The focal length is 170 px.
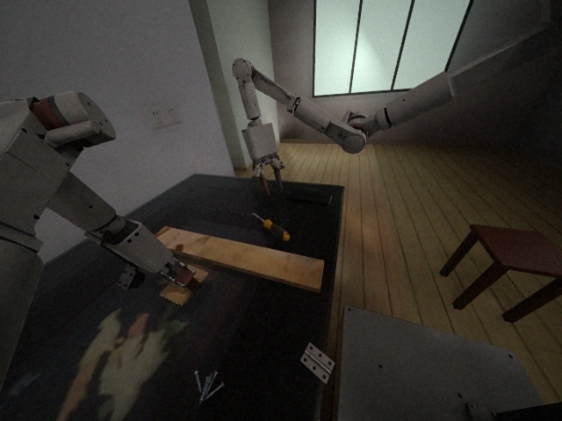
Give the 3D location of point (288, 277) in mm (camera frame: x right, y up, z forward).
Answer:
(18, -159, 412)

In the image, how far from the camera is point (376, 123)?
0.471 m

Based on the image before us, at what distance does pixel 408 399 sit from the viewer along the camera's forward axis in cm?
53.8

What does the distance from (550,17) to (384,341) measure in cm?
89.1

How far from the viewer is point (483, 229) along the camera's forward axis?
977mm

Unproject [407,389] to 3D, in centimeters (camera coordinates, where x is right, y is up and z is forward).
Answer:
(40.6, -57.4, 55.5)

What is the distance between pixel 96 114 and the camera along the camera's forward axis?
17.5 centimetres

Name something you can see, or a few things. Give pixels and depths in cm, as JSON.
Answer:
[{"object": "silver metal hinge", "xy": [325, 367], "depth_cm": 29.0}, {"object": "black rectangular slab", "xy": [313, 196], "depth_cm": 69.2}, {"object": "long light wooden plank", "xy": [262, 265], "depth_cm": 44.6}]

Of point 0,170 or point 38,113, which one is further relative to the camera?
point 38,113

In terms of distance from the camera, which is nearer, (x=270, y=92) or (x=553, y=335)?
(x=270, y=92)

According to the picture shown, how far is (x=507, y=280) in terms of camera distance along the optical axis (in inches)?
46.88

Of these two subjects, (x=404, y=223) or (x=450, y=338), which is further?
(x=404, y=223)

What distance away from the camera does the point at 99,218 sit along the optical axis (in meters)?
0.218

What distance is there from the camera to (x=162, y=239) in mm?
561

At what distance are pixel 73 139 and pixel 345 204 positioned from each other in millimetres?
2113

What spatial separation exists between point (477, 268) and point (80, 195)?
2.039m

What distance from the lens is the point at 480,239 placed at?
36.88 inches

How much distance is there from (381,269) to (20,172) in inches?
63.64
